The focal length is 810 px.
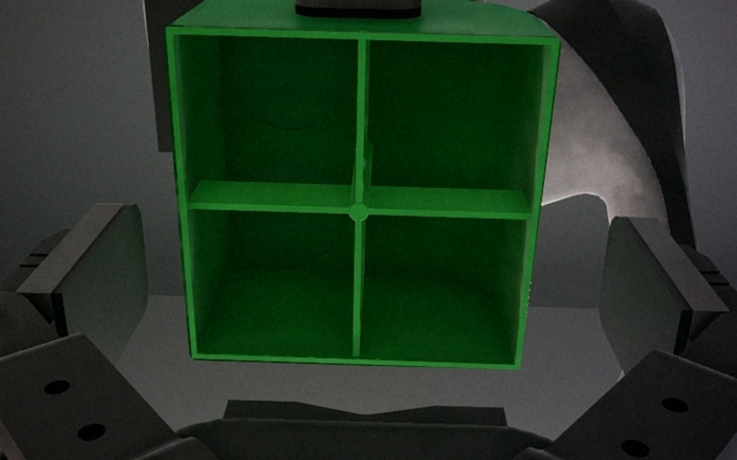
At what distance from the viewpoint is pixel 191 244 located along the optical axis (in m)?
0.146

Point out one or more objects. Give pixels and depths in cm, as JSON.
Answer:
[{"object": "green block", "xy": [317, 155], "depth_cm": 17.4}]

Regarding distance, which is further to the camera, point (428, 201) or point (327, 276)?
point (327, 276)

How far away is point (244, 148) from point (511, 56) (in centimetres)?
6.0

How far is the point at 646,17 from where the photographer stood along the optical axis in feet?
1.229

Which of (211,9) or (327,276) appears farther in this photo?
(327,276)

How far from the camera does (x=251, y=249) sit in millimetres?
184

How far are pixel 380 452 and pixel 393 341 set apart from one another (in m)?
0.078

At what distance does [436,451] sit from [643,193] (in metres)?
0.317

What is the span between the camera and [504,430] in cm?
8.5

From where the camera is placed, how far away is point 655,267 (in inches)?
4.80

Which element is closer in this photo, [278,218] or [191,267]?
[191,267]

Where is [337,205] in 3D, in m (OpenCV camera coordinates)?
(-0.005, -0.004, 0.142)

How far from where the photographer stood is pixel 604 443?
0.074m

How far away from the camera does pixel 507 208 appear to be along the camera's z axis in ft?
0.469

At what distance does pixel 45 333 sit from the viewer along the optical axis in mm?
100

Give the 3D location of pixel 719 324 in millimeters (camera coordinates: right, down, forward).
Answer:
(45, 12, 105)

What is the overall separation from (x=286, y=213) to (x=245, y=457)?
0.343 ft
